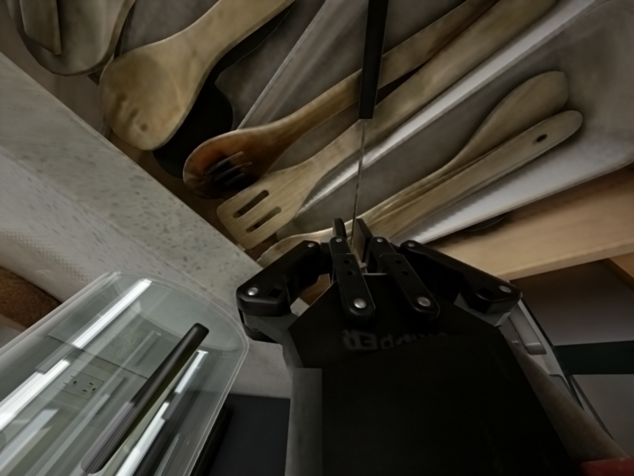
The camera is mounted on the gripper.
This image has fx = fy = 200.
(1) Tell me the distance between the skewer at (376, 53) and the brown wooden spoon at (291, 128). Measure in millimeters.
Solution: 74 mm
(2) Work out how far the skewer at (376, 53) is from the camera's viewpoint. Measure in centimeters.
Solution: 12.5 cm
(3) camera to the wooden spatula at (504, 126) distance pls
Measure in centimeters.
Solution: 15.2 cm
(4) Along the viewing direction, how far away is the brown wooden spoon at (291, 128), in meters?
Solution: 0.163 m
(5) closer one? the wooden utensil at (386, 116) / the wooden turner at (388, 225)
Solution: the wooden utensil
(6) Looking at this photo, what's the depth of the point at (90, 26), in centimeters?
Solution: 14.4 cm
